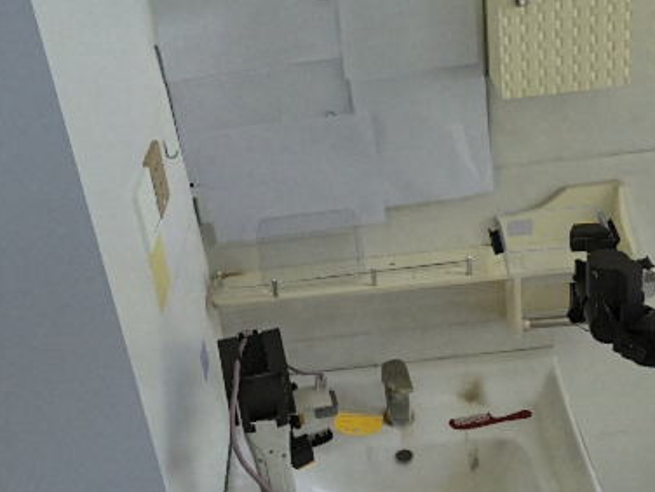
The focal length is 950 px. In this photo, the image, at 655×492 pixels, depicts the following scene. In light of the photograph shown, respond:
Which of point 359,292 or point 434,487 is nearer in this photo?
point 359,292

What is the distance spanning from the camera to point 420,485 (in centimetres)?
172.2

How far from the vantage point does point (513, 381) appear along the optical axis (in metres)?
1.767

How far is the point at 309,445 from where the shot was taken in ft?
5.353

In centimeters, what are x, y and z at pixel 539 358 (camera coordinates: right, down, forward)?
(39.2, 20.8, 176.2)

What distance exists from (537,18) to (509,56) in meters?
0.067

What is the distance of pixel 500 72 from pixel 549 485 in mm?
677

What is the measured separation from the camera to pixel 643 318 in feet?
4.290

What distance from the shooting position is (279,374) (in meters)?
1.320

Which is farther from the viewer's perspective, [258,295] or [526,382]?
[526,382]

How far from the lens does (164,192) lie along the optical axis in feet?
4.408

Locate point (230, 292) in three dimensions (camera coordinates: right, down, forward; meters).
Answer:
(-0.166, 0.079, 1.629)

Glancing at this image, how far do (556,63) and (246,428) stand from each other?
68.5 centimetres

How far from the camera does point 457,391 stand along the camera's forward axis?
177.2 centimetres

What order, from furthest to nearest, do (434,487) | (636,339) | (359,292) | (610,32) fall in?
(434,487), (359,292), (610,32), (636,339)

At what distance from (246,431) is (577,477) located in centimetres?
58.2

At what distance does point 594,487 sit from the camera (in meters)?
1.500
